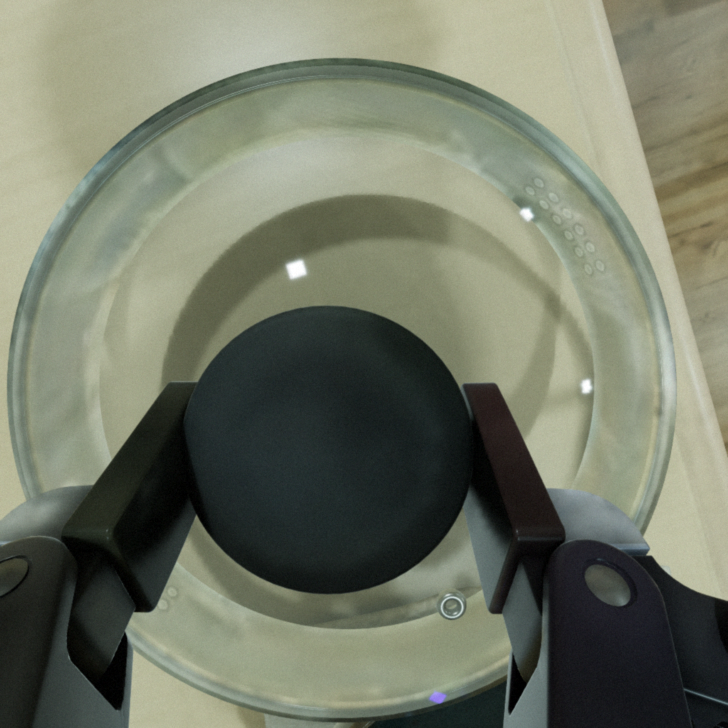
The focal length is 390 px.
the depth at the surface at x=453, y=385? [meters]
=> 0.072 m
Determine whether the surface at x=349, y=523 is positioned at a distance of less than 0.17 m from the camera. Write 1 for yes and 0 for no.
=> 1
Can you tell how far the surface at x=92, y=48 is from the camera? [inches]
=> 6.8 in
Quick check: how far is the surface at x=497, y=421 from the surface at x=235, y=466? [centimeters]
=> 4.8 cm
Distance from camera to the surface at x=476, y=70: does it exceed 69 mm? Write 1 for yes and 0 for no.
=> 1
